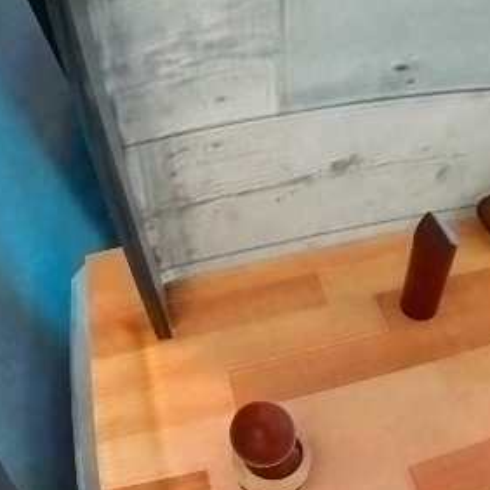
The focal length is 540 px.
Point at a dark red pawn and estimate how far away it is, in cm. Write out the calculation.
Location: (273, 431)
Opposite edges: (231, 445), (296, 435)
Apparent span = sqrt((296 - 231)^2 + (445 - 435)^2) = 66 px
Actual span ≈ 3.0 cm
Distance from the camera = focal length * actual span / apparent span = 540 * 3.0 / 66 = 24.5 cm
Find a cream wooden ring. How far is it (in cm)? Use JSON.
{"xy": [289, 485], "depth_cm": 25.7}
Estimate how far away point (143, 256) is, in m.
0.28
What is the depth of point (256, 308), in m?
0.35
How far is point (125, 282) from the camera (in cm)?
36.5
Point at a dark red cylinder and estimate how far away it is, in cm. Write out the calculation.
Location: (417, 297)
Opposite edges: (408, 262), (449, 274)
Apparent span = sqrt((449 - 408)^2 + (274 - 262)^2) = 43 px
Actual span ≈ 2.6 cm
Distance from the camera = focal length * actual span / apparent span = 540 * 2.6 / 43 = 32.7 cm
